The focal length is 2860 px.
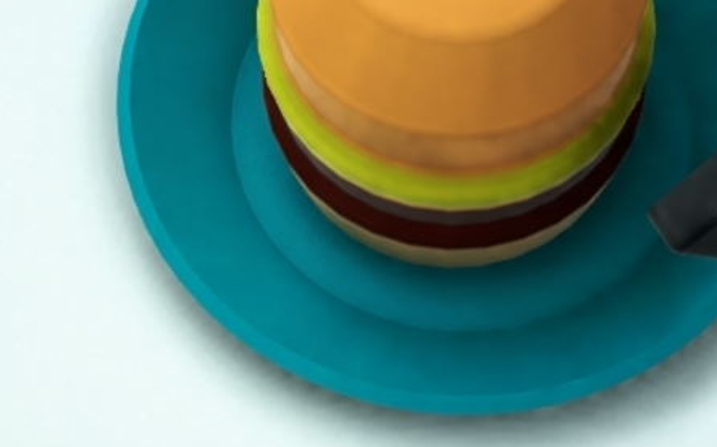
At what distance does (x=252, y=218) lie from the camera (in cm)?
40.5

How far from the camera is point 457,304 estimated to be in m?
0.400

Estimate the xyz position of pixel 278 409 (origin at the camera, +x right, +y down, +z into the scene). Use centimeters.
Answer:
(-1.1, 2.6, 39.7)

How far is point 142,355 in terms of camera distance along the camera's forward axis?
40.1 centimetres

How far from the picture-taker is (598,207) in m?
0.405

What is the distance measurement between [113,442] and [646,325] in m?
0.075

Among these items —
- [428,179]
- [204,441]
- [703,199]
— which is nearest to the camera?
[703,199]

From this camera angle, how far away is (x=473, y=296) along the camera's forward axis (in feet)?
1.313

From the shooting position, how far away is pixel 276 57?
37.8 cm

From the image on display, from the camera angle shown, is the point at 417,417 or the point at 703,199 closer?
the point at 703,199

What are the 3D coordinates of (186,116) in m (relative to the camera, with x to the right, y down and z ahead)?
(-0.024, -0.015, 0.407)

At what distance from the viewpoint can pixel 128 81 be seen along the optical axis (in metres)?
0.403

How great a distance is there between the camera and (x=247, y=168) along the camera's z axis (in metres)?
0.409

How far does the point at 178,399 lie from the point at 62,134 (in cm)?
4.5

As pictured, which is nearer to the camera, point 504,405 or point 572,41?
point 572,41

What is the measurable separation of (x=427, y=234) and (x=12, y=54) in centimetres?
7.4

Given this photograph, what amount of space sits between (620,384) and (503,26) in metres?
0.069
